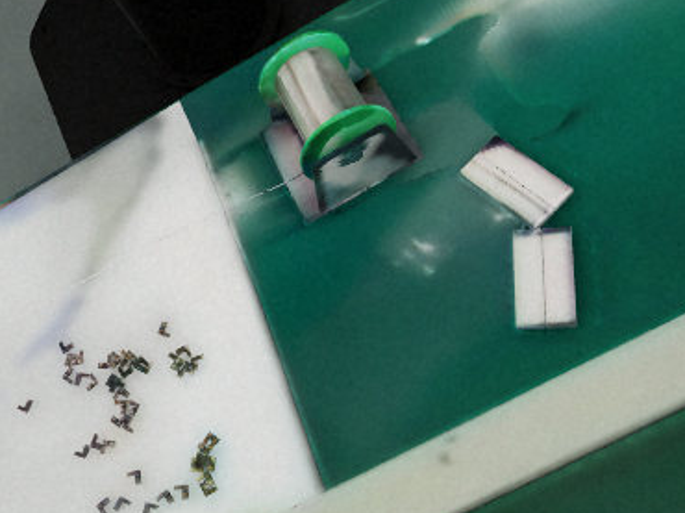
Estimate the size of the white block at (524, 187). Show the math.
Actual span ~ 6.6 cm
Endpoints: (478, 153), (555, 210)
Span in the image = sqrt((555 - 478)**2 + (210 - 153)**2) = 96 px
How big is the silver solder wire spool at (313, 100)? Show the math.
Actual span ~ 11.4 cm
Endpoints: (281, 44), (365, 190)
Span in the image = sqrt((365 - 281)**2 + (190 - 44)**2) = 168 px
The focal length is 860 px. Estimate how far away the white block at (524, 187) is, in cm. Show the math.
Depth = focal length * actual span / span in the image = 860 * 6.6 / 96 = 59.1 cm
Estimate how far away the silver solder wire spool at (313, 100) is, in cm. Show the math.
Depth = focal length * actual span / span in the image = 860 * 11.4 / 168 = 58.4 cm
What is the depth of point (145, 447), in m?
0.59
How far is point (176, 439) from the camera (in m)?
0.59
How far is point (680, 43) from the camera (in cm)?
57.3
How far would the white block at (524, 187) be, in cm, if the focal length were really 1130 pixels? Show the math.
Depth = focal length * actual span / span in the image = 1130 * 6.6 / 96 = 77.7 cm
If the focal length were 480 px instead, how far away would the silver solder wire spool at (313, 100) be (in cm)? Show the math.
Depth = focal length * actual span / span in the image = 480 * 11.4 / 168 = 32.6 cm
